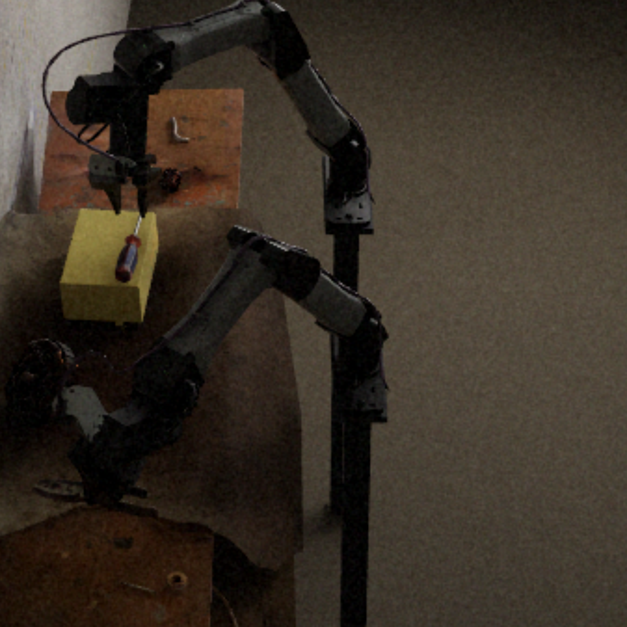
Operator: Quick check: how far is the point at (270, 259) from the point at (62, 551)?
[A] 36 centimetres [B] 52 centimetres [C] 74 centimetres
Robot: [B] 52 centimetres
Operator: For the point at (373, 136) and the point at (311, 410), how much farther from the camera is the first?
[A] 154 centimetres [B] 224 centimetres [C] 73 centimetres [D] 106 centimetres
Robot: [C] 73 centimetres
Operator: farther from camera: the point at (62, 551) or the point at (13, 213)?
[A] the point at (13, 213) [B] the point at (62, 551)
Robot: [A] the point at (13, 213)
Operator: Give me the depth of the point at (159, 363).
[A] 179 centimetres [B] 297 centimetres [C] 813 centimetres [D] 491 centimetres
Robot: [B] 297 centimetres
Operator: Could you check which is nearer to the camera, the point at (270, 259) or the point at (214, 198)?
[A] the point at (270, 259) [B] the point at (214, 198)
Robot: [A] the point at (270, 259)
